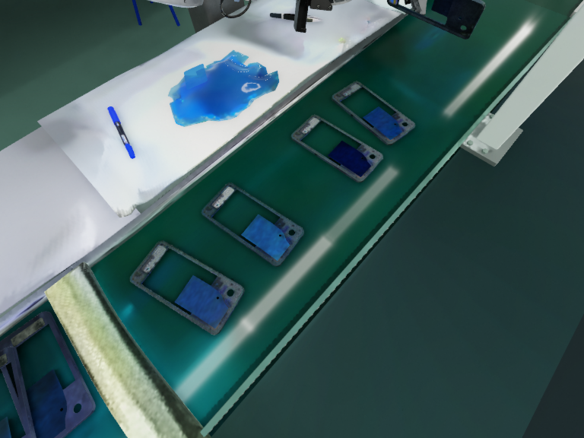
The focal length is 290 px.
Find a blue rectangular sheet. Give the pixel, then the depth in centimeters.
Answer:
(214,309), 41.1 centimeters

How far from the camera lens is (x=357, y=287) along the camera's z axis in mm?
412

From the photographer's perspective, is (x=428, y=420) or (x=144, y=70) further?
(x=144, y=70)

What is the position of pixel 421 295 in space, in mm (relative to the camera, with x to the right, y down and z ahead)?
(183, 108, 404)

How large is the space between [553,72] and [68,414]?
76.4 centimetres

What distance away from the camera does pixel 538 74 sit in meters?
0.388

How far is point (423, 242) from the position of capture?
438mm

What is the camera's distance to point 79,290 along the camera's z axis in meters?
0.423

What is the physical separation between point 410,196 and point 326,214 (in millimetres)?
142

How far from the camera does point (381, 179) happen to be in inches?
20.00

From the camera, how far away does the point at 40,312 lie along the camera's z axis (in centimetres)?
41.7

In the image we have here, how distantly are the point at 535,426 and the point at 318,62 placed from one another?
68.0 cm

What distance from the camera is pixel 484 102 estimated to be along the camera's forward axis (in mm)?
582

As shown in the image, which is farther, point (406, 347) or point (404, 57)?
point (404, 57)

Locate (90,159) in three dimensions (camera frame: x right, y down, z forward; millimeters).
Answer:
(-360, -106, 511)

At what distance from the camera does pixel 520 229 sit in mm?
444

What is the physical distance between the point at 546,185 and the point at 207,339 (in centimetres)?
59.0

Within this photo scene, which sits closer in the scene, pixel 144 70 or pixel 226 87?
pixel 226 87
